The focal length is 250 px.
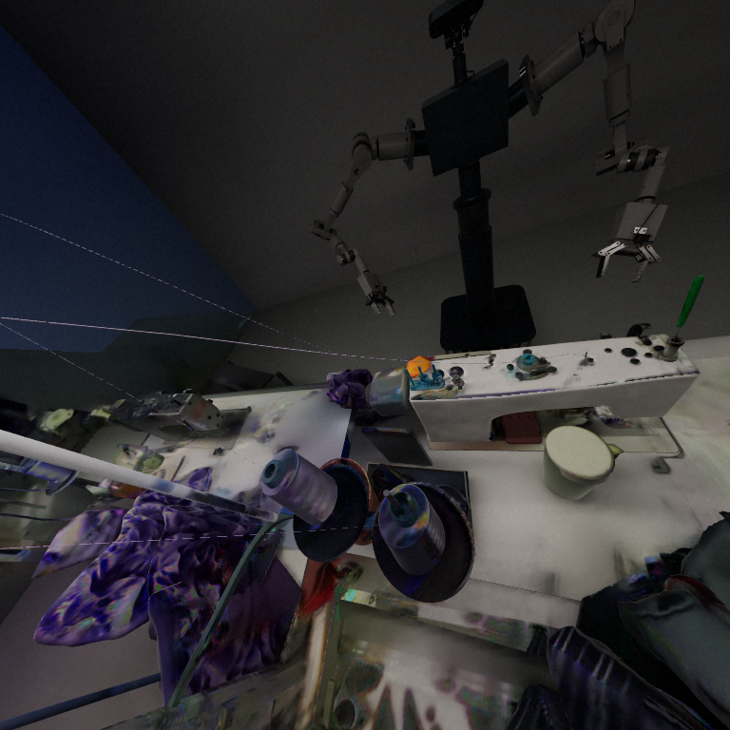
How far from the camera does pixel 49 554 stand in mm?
819

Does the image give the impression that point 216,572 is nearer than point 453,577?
No

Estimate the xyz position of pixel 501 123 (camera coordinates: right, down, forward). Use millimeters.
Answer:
(481, -853, 875)

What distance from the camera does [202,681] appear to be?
0.497 m

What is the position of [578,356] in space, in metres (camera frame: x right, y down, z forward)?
(0.407, -0.015, 0.474)

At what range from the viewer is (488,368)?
53.8 centimetres

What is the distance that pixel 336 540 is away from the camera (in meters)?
0.368

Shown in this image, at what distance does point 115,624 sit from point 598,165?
188.7 centimetres

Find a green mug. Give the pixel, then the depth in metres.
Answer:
(556, 477), 0.472 metres

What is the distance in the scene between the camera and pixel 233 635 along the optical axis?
22.16 inches

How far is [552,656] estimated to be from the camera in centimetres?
26.9

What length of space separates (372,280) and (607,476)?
89.6 centimetres

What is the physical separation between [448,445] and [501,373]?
0.938 ft

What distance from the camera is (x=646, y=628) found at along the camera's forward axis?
289mm

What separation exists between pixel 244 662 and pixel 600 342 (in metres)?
0.999

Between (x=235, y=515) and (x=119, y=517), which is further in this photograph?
(x=119, y=517)

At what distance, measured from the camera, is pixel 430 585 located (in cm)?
29.7

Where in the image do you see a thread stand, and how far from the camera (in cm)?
(450, 583), 29.4 cm

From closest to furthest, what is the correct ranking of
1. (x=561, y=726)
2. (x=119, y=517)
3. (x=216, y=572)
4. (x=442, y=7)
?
1. (x=561, y=726)
2. (x=216, y=572)
3. (x=442, y=7)
4. (x=119, y=517)

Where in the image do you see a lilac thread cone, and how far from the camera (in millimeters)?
[313,498], 330 millimeters
